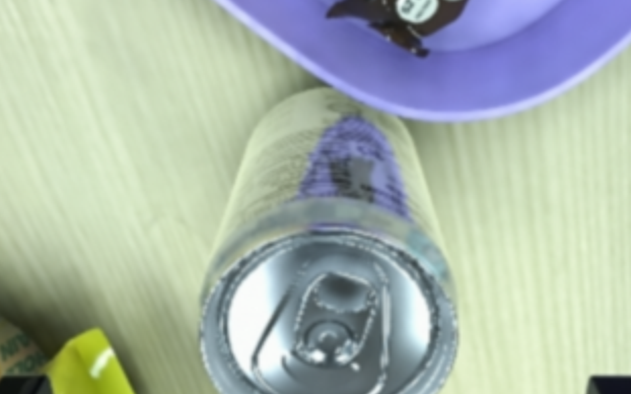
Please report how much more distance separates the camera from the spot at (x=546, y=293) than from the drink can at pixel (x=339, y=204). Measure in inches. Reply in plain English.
The gap is 4.6 inches.
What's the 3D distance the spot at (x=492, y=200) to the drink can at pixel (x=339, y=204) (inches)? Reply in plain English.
~4.7 inches
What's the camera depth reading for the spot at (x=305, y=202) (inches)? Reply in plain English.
5.5 inches from the camera.
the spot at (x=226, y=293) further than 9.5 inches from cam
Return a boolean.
false
